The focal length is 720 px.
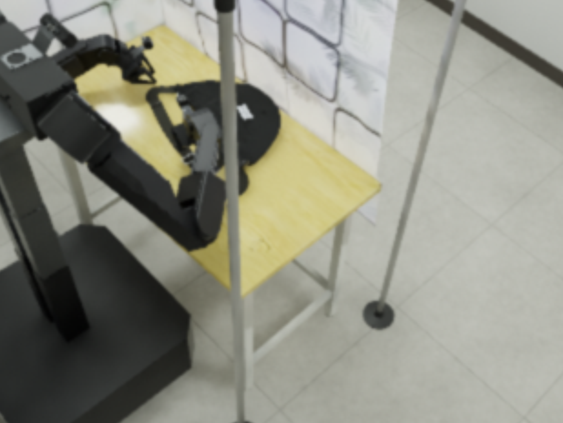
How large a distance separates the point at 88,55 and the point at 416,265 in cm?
144.7

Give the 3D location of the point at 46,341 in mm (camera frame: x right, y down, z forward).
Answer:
(-725, 405, 2304)

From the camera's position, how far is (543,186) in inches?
121.86

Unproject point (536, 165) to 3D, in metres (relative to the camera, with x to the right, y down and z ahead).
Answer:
(1.159, -0.212, 3.177)

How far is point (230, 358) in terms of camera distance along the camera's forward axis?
100.30 inches

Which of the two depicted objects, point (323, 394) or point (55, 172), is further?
point (55, 172)

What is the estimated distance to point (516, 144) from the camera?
325.2 centimetres

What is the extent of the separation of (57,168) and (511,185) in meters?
1.94

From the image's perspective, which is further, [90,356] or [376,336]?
[376,336]

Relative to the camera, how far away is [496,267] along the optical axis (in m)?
2.82

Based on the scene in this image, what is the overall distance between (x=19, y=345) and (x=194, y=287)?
25.94 inches

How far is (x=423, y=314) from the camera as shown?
8.774 feet

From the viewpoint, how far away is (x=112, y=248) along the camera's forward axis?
253.1cm

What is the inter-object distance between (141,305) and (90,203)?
28.77 inches

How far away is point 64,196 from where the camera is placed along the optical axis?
2984 millimetres

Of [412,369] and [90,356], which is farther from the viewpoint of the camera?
[412,369]

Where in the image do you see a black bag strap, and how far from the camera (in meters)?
(159, 117), 2.226 meters

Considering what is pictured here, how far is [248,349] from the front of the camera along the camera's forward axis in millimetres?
2237
